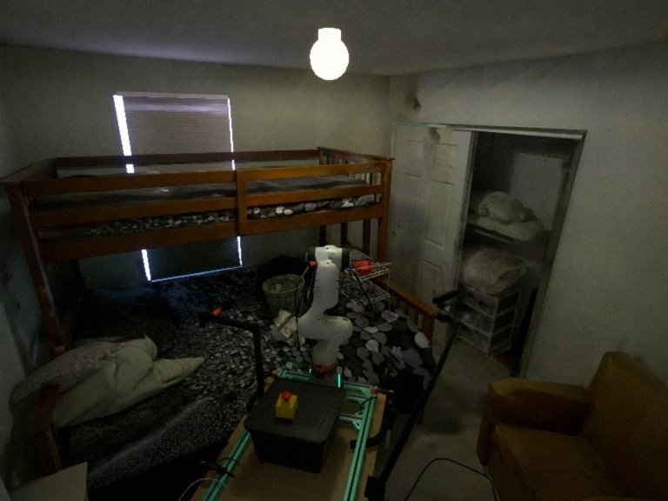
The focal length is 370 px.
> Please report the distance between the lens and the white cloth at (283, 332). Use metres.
That's 2.14 meters.
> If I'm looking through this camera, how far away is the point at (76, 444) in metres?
1.59 meters from the camera.
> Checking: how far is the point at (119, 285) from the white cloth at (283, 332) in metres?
1.65 meters
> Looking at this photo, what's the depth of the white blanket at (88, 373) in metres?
It's 1.69 meters away.
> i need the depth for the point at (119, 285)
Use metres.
2.93 meters from the camera.
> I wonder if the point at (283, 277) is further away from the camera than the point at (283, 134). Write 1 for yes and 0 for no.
0
